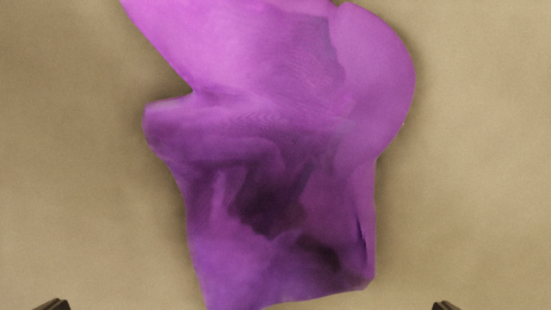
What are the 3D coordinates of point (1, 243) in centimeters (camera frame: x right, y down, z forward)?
(-9.3, 3.0, 20.6)

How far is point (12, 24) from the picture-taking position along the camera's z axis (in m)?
0.161

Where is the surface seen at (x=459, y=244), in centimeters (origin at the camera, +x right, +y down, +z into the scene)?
(6.1, 3.0, 20.4)

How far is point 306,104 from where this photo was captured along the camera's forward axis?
0.158m

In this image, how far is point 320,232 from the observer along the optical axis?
0.604 ft

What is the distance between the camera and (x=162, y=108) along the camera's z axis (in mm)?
165

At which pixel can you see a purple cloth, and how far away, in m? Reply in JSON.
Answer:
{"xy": [294, 108], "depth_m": 0.160}

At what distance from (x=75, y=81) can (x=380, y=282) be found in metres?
0.121

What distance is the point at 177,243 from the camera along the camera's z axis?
205mm

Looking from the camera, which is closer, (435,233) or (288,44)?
(288,44)

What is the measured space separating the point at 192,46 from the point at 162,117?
2.6 cm

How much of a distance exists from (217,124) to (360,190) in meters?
0.046

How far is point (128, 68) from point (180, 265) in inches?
2.98

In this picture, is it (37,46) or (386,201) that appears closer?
(37,46)

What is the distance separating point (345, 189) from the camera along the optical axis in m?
0.174

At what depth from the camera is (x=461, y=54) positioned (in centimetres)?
16.5

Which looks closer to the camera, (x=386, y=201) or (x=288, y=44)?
(x=288, y=44)

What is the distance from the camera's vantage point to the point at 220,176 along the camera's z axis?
177mm
